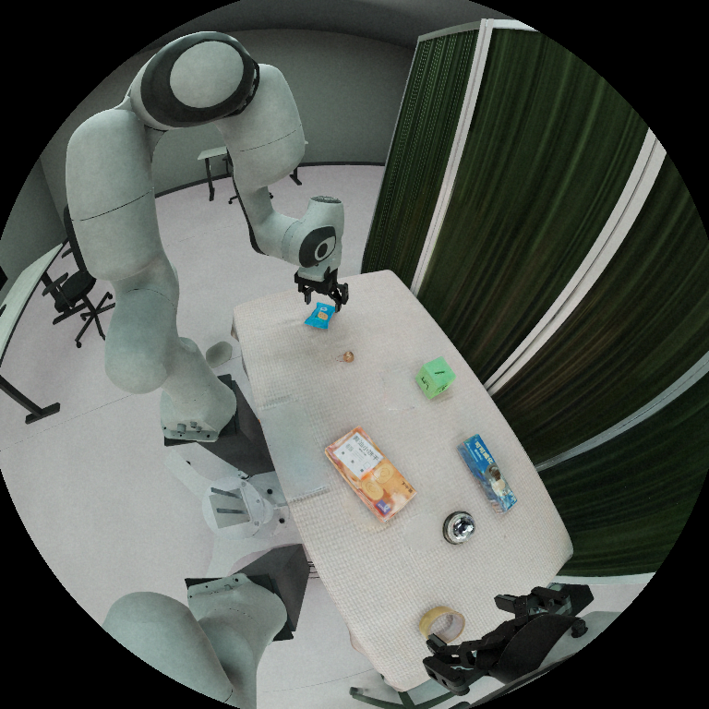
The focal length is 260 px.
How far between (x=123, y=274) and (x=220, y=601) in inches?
20.94

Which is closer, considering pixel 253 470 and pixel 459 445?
pixel 459 445

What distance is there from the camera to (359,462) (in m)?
0.52

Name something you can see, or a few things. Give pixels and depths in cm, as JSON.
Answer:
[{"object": "silver call bell", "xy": [459, 534], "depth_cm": 42.9}, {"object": "orange cookie box", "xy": [378, 498], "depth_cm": 47.3}, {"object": "green number cube", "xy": [441, 375], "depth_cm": 62.7}, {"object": "blue cookie package", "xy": [492, 492], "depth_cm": 48.9}]

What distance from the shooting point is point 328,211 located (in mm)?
468

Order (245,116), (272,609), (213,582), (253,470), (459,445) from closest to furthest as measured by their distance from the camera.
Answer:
(245,116) < (272,609) < (213,582) < (459,445) < (253,470)

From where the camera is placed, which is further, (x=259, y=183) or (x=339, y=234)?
(x=339, y=234)

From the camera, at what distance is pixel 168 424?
47.6 cm

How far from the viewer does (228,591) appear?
29.8cm

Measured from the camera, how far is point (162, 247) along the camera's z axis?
0.25m

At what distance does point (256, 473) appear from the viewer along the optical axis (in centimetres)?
99.1

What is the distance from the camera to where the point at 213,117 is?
0.14m

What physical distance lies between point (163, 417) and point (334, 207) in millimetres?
603

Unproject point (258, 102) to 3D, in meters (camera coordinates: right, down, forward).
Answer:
(-0.110, -0.286, 0.176)

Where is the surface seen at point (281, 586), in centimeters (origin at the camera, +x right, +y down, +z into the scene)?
(-16.0, 50.6, 38.0)

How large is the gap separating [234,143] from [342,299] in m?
0.50

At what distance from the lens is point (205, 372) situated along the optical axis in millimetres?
440

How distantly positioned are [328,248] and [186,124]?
15.14 inches
